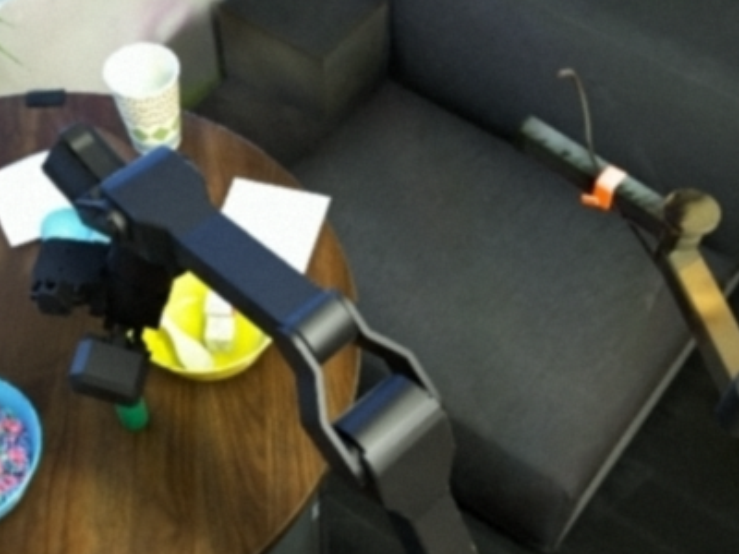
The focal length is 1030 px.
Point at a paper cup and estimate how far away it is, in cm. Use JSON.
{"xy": [150, 122], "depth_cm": 122.2}
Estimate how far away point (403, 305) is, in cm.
196.9
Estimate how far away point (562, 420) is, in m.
1.86
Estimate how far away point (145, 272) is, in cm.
81.8
